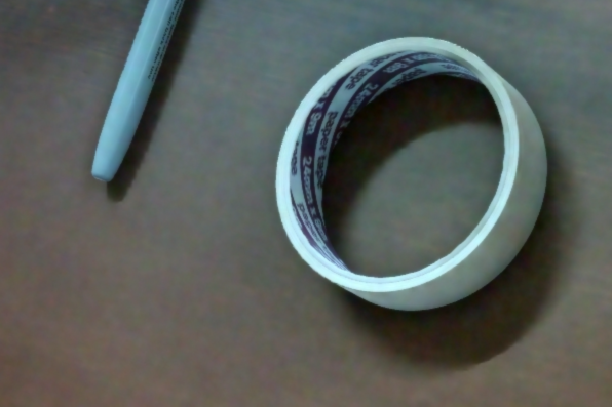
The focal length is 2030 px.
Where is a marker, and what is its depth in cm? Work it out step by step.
Position in the image: (145, 76)
Edge pixels: (124, 64), (156, 76)
Size in pixels = √((156 − 124)² + (76 − 64)²) = 34 px
Real size ≈ 1.2 cm
Distance = focal length × real size ÷ size in pixels = 2030 × 1.2 ÷ 34 = 71.6 cm
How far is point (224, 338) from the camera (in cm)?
71.1
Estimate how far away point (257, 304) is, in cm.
71.0
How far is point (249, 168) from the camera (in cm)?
73.0
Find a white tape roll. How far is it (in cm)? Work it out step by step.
Position in the image: (507, 237)
Edge pixels: (343, 287), (481, 59)
Size in pixels = √((481 − 343)² + (287 − 59)²) = 267 px
Real size ≈ 8.8 cm
Distance = focal length × real size ÷ size in pixels = 2030 × 8.8 ÷ 267 = 66.9 cm
